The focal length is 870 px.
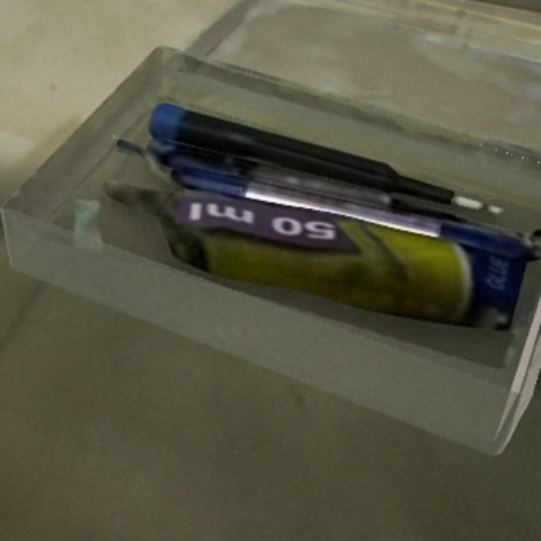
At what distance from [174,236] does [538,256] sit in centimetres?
12.2

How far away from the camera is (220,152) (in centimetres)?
32.8

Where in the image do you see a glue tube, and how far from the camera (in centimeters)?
(441, 279), 29.1 centimeters

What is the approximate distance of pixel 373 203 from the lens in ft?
1.044

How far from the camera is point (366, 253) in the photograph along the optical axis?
0.951 ft

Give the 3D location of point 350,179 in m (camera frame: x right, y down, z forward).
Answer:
(0.028, -0.033, 0.326)

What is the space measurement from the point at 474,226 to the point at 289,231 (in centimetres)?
6.7

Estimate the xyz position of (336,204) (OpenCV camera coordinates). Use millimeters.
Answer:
(22, -23, 314)

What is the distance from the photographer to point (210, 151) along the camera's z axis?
328mm

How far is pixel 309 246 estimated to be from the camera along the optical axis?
11.54 inches

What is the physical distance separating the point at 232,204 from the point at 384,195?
5.6 cm

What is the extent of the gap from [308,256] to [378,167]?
5.3 centimetres

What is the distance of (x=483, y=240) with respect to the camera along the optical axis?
0.308m

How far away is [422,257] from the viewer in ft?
0.976

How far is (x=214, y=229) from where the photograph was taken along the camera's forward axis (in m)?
0.290
